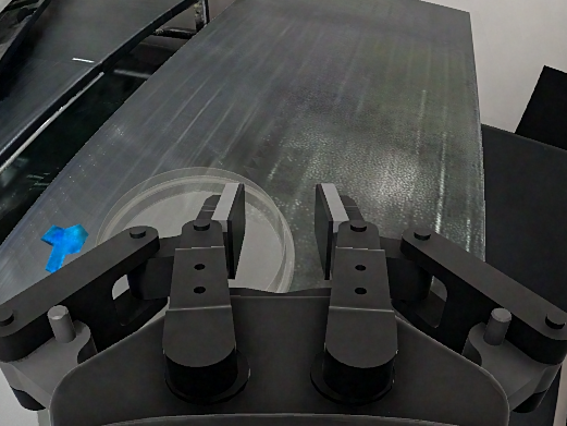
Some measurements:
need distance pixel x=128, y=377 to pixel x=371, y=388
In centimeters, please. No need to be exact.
Roughly 4 centimeters
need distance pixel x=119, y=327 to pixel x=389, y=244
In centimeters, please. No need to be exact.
Roughly 8 centimeters
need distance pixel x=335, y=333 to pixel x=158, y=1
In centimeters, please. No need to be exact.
Roughly 44 centimeters
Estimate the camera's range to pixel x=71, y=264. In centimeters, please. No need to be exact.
Roughly 9 centimeters
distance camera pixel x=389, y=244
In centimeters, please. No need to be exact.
Roughly 12 centimeters
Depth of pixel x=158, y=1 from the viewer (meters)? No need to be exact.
Roughly 0.39 meters
